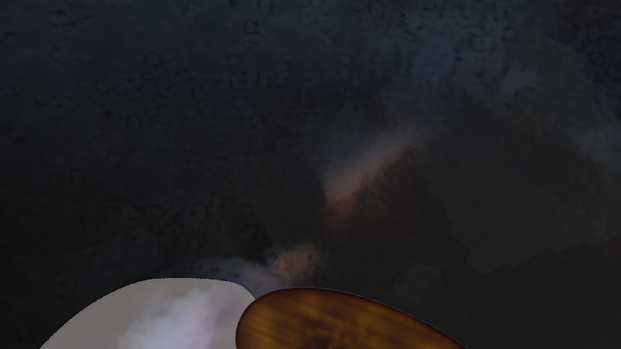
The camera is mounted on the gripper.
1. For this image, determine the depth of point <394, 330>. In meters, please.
Depth: 0.337 m.
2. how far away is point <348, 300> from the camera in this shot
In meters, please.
0.340 m.
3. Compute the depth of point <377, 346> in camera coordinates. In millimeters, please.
Point <377, 346> sits about 335 mm away.
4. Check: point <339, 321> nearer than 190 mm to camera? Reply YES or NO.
NO
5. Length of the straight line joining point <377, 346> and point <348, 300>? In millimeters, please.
My estimate is 25 mm.
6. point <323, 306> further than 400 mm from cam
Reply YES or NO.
NO
